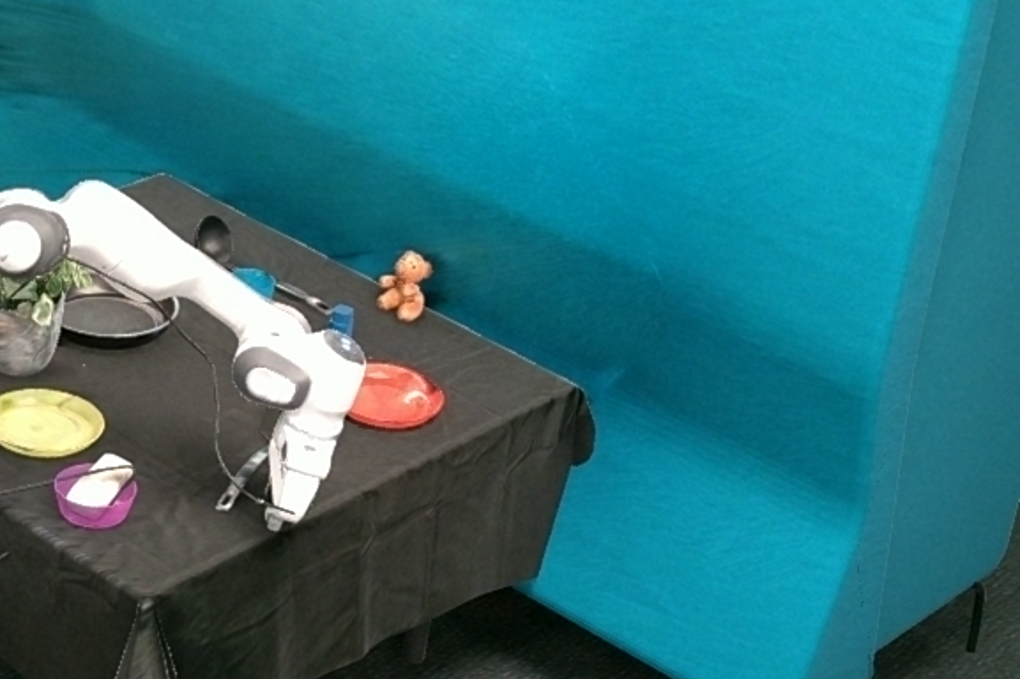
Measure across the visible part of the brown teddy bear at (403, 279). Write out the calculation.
Actual size ≈ 9.8 cm
Edges: (397, 307), (410, 251)
Size in the image = √((410 - 397)² + (307 - 251)²) = 57 px
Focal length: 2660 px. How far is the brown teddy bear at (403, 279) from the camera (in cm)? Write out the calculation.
Distance = focal length × actual size / size in the image = 2660 × 9.8 / 57 = 457.3 cm
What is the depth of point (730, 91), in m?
3.91
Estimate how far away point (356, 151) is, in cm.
447.0
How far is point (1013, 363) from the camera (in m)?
4.38
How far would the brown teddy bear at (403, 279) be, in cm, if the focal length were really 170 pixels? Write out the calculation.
Distance = focal length × actual size / size in the image = 170 × 9.8 / 57 = 29.2 cm
